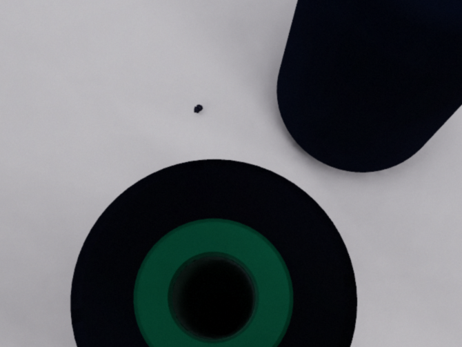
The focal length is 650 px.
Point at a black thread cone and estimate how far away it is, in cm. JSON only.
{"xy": [226, 322], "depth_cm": 23.0}
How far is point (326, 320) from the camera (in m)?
0.12
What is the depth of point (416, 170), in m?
0.24
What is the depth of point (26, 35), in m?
0.25
